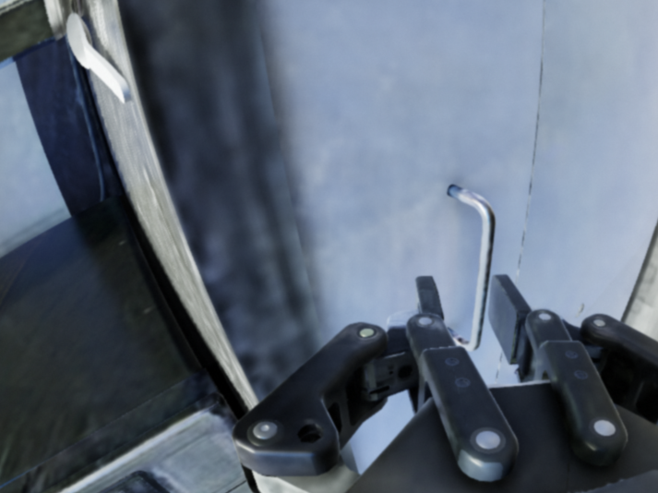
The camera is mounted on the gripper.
(1) For alignment with the cupboard door at (620,80), is a rightward move of the end effector required? Answer yes or no.
Solution: yes
(2) Could you estimate how far point (19,390) is from the camera (cm)?
Solution: 24.5
(3) Would the gripper still be short of the cupboard door at (620,80) after advancing 14 cm in the direction it points? Answer yes or no.
Solution: yes
(4) Homework: in the wrist camera image, how far above or below the gripper axis is the white spoon (cm)?
Solution: 13.5 up
(5) Question for the scene: gripper goes 7 cm ahead in its facing direction — is the white spoon still beyond it? Answer yes or no.
Solution: no
(6) How long is a straight line from the fingertips to point (511,276) (cm)?
Solution: 14.2
